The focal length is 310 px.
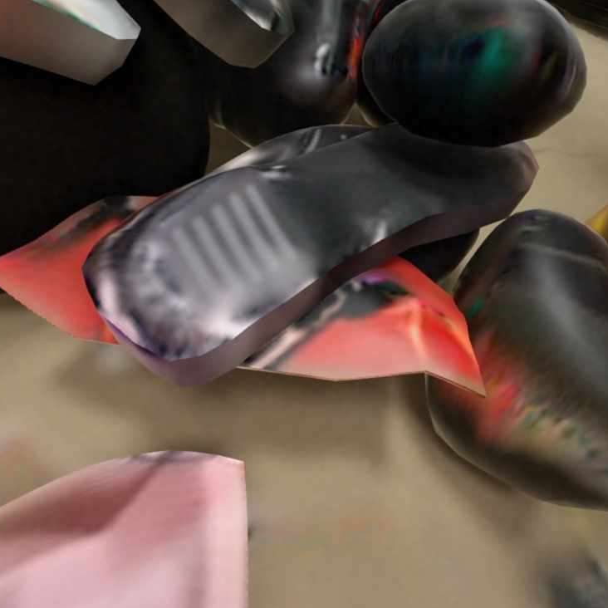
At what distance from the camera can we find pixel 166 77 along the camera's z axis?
0.118 m

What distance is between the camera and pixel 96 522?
6.9 cm

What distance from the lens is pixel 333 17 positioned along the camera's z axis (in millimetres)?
151

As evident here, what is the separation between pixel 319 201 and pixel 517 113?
0.067 metres

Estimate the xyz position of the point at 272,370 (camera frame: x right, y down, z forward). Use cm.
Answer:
(-1.0, 2.0, 9.0)

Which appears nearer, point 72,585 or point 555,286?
point 72,585

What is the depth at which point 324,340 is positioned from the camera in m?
0.095

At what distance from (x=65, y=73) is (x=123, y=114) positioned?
0.061 feet

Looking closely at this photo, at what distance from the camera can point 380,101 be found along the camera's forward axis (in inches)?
4.88

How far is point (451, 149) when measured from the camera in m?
0.141

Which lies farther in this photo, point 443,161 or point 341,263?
point 443,161

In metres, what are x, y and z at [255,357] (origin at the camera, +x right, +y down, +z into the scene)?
(-0.015, 0.016, 0.091)

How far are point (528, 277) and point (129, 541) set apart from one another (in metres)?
0.132

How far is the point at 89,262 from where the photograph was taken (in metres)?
0.074

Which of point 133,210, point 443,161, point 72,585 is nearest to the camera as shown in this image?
point 72,585

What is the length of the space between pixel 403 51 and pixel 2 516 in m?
0.189

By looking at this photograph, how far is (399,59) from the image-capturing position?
108mm

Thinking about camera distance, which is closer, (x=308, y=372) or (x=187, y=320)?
(x=187, y=320)

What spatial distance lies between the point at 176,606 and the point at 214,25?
0.571ft

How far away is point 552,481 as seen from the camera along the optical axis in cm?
10.4

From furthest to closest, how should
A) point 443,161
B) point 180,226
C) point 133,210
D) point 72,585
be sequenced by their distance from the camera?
1. point 443,161
2. point 133,210
3. point 180,226
4. point 72,585

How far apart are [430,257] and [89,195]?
0.143 meters

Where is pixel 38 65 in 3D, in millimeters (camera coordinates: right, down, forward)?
(-77, -70, 88)
